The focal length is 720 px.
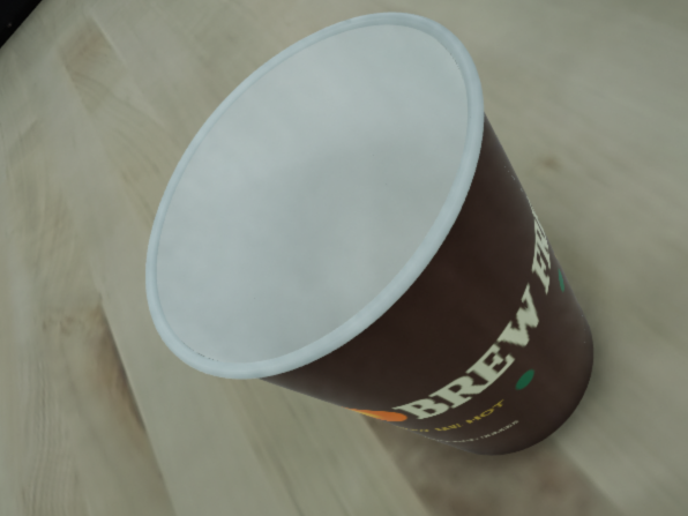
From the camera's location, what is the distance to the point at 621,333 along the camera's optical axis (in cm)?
20.8

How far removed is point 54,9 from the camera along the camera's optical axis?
2.224ft

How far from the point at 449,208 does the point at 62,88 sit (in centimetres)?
52.1

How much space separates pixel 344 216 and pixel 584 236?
7.9 centimetres

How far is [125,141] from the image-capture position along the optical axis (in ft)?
1.50

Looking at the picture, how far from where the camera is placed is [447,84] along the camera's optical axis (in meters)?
0.17

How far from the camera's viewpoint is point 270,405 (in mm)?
276

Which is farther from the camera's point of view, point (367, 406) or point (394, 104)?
point (394, 104)

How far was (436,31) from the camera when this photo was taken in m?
0.15

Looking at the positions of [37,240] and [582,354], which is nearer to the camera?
[582,354]

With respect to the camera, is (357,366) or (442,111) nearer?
(357,366)

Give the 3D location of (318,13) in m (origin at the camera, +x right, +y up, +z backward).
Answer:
(-0.014, 0.133, -0.392)

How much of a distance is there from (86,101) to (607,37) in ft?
1.28

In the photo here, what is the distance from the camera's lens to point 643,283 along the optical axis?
0.21m

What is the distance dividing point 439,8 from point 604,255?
16.1 cm

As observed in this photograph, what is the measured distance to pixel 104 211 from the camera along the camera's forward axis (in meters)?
0.43

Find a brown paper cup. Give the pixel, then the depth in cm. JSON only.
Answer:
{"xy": [343, 158], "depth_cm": 20.3}

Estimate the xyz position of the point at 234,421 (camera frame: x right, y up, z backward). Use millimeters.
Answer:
(-43, -65, -283)
